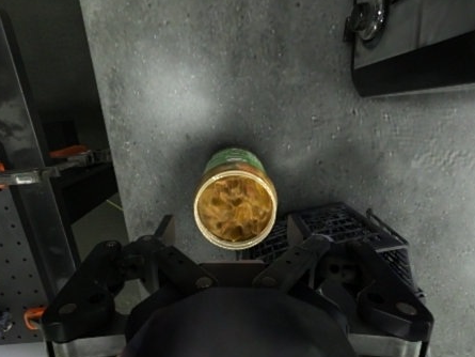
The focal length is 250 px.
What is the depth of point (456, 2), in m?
0.146
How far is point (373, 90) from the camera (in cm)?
25.6
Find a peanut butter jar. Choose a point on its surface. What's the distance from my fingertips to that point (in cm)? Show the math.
Where the fingertips would meet: pixel (231, 221), depth ≈ 20.2 cm
Peanut butter jar: pixel (238, 185), depth ≈ 21.4 cm
Ahead = object depth - fingertip depth = 21.4 - 20.2 = 1.2 cm
Right of the fingertips ≈ 0.7 cm
Down from the fingertips ≈ -2.8 cm
Distance = √(ahead² + right² + down²) = √(1.2² + 0.7² + (-2.8)²) = 3.1 cm
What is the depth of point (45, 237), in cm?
34.7
